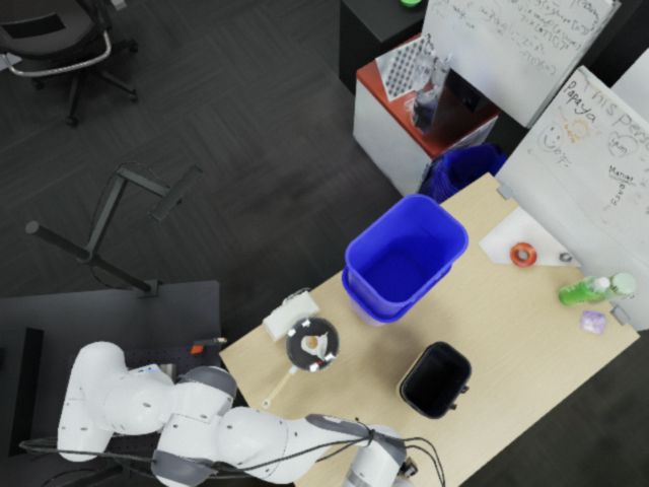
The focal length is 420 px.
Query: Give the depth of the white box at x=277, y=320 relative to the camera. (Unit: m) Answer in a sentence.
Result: The camera is 1.33 m from the white box at x=277, y=320.
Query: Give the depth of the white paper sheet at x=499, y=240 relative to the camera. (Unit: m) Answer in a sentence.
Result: The camera is 1.46 m from the white paper sheet at x=499, y=240.
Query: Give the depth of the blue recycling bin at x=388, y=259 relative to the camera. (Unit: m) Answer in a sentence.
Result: The camera is 1.32 m from the blue recycling bin at x=388, y=259.
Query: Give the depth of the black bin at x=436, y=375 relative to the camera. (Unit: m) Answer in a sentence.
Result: The camera is 1.27 m from the black bin at x=436, y=375.
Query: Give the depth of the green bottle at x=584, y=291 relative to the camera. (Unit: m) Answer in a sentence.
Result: The camera is 1.25 m from the green bottle at x=584, y=291.
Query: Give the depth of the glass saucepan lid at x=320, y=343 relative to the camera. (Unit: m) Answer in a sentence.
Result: The camera is 1.27 m from the glass saucepan lid at x=320, y=343.
